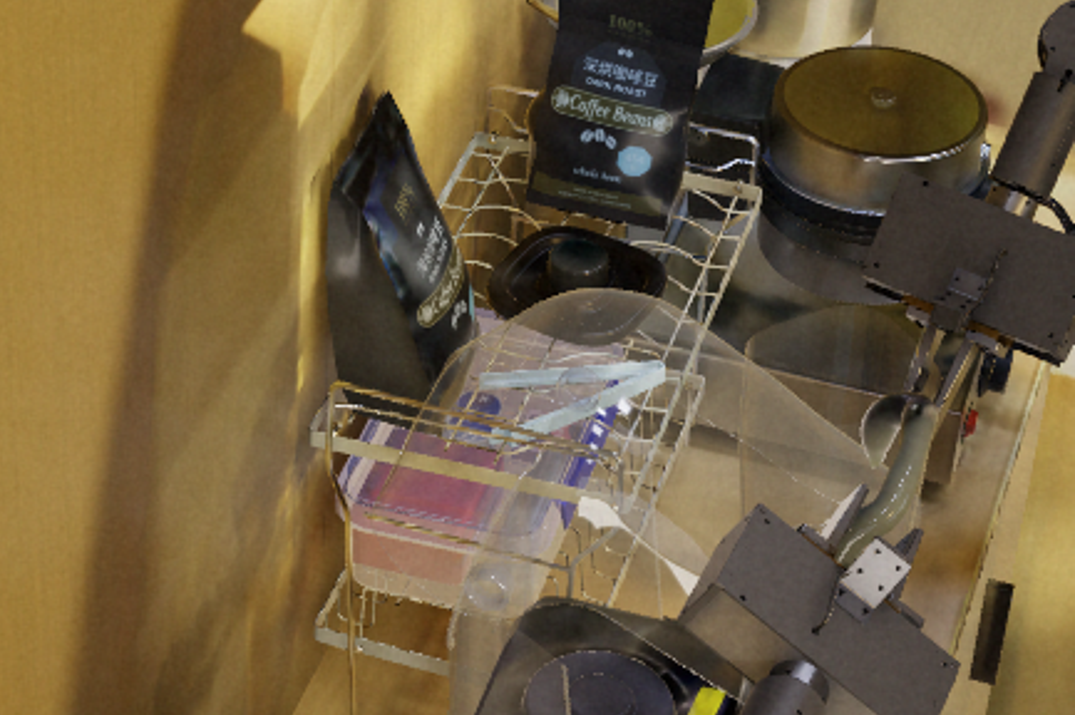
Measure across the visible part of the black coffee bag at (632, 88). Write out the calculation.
Physical size ≈ 11.6 cm
Edges: (548, 70), (695, 102)
Size in the image = √((695 - 548)² + (102 - 70)²) = 150 px
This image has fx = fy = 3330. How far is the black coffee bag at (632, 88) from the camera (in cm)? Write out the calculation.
Depth = focal length × physical size / size in the image = 3330 × 11.6 / 150 = 257.5 cm
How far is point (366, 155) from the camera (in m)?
2.33
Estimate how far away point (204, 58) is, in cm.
200.9
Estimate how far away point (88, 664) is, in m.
2.06
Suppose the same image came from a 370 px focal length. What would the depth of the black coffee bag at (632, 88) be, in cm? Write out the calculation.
Depth = focal length × physical size / size in the image = 370 × 11.6 / 150 = 28.6 cm
